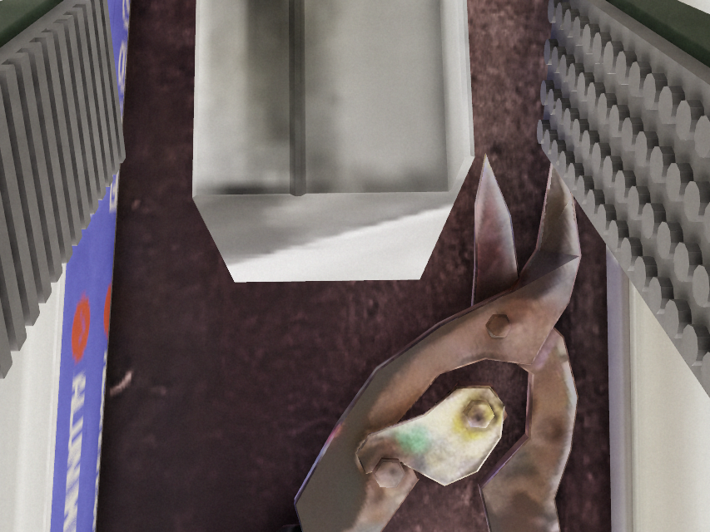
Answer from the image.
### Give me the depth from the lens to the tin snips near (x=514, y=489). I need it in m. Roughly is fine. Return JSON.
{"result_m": 0.29}

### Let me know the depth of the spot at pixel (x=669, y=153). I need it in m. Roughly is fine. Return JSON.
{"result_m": 0.08}

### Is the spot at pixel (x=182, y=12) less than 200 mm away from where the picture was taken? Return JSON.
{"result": false}

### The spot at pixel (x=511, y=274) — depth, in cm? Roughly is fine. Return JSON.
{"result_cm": 28}

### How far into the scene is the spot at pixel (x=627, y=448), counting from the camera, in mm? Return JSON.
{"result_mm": 294}

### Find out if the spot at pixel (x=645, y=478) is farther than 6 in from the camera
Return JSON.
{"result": true}

